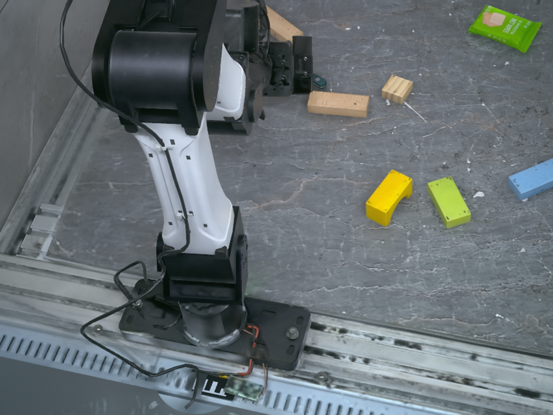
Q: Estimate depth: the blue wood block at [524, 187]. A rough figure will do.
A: roughly 1.3 meters
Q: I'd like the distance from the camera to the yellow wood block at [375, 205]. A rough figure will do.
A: roughly 1.2 meters
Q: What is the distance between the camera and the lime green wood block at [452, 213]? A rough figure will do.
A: roughly 1.2 meters
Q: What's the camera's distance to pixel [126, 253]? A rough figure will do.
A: roughly 1.3 meters
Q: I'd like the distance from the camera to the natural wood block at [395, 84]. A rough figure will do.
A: roughly 1.4 meters
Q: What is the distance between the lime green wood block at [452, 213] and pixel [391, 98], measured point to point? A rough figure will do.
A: roughly 0.2 meters
